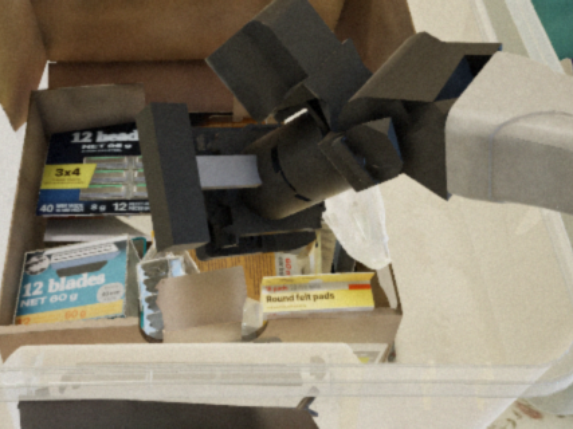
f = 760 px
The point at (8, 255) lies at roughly 0.56 meters from the camera.
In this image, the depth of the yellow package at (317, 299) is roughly 0.54 meters.
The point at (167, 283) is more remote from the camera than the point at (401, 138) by 0.14 meters.
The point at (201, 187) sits 0.48 meters from the camera.
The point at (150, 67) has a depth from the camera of 0.76 meters.
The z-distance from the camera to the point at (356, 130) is 0.39 meters.
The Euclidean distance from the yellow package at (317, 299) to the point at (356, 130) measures 0.18 meters.
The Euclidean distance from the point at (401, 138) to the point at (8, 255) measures 0.32 meters.
